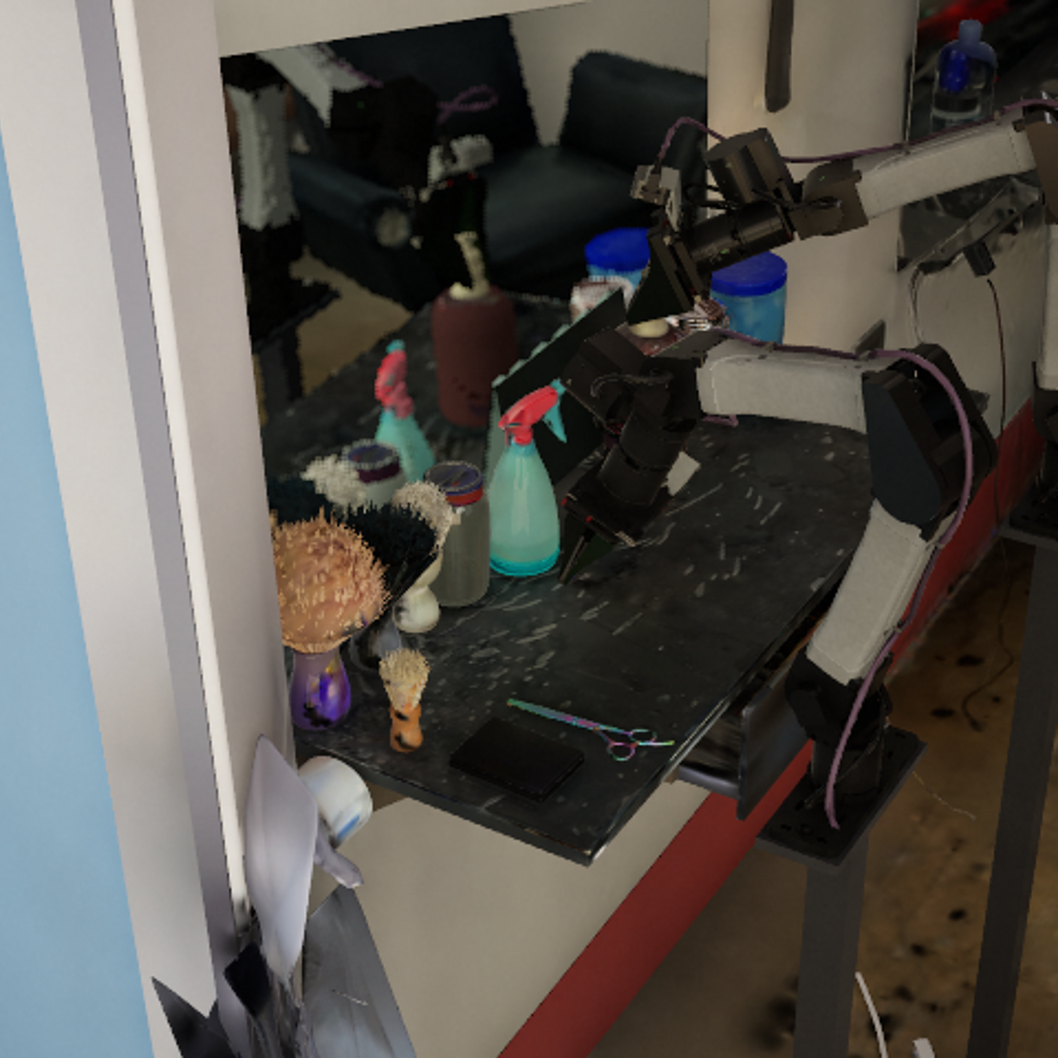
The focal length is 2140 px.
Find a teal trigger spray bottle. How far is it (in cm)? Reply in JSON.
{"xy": [538, 532], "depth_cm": 233.0}
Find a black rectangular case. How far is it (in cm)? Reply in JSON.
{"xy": [545, 768], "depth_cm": 204.4}
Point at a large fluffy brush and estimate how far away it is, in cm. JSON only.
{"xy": [322, 554], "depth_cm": 203.1}
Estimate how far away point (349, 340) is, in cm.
213.1
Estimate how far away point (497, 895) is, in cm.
276.7
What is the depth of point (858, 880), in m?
2.041
